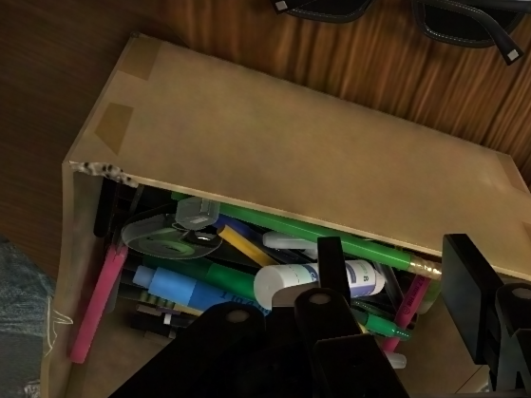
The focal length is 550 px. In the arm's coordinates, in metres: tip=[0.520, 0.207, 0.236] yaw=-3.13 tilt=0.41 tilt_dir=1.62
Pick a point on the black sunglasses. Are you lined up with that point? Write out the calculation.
Black sunglasses: pixel (474, 15)
Where the gripper would land: (346, 43)
Offset right in the image: about 0.052 m
Offset up in the image: about 0.028 m
Image right, in the arm's axes = (cos(yaw), sin(yaw)) = (cos(-3.13), sin(-3.13)) = (-1.000, -0.012)
Image up, in the arm's axes = (-sin(yaw), cos(yaw)) = (0.012, -1.000)
Move = offset right * image right + offset up * image up = 0.052 * (-1.000, -0.012) + 0.028 * (0.012, -1.000) = (-0.052, -0.029) m
New position = tip + move = (0.520, 0.207) + (-0.052, -0.029) = (0.468, 0.178) m
Length of the move = sqrt((-0.052)^2 + (-0.029)^2) = 0.060 m
Lined up (within 0.02 m)? 0.060 >= 0.02, so no
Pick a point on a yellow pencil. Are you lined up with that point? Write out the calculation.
Yellow pencil: pixel (237, 241)
Where the gripper would land: (346, 43)
Offset right in the image: about -0.061 m
Offset up in the image: about -0.079 m
Image right, in the arm's axes = (cos(yaw), sin(yaw)) = (cos(-3.13), sin(-3.13)) = (-1.000, -0.012)
Image up, in the arm's axes = (-sin(yaw), cos(yaw)) = (0.012, -1.000)
Move = offset right * image right + offset up * image up = -0.061 * (-1.000, -0.012) + (-0.079) * (0.012, -1.000) = (0.060, 0.080) m
New position = tip + move = (0.520, 0.207) + (0.060, 0.080) = (0.580, 0.287) m
Length of the move = sqrt(0.060^2 + 0.080^2) = 0.100 m
Lined up (within 0.02 m)? 0.100 >= 0.02, so no
